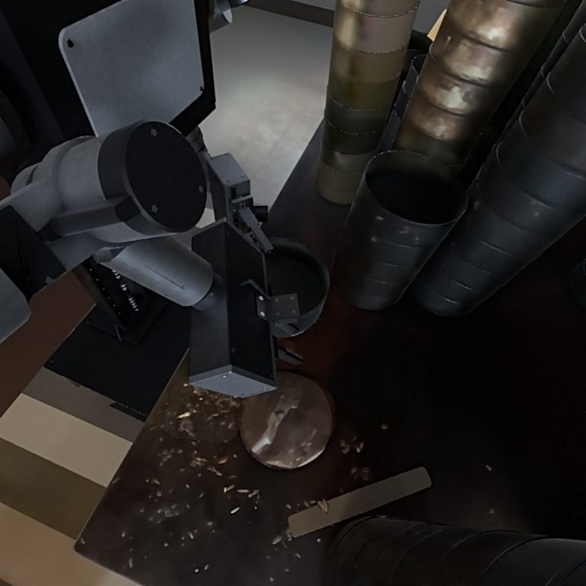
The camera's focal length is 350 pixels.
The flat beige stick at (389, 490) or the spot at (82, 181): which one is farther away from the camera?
flat beige stick at (389, 490)
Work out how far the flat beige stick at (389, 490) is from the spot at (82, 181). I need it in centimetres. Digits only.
55.8
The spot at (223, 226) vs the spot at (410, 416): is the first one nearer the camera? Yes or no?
Yes.
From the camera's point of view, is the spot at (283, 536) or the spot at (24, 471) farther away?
spot at (24, 471)
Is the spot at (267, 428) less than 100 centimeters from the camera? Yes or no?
Yes.
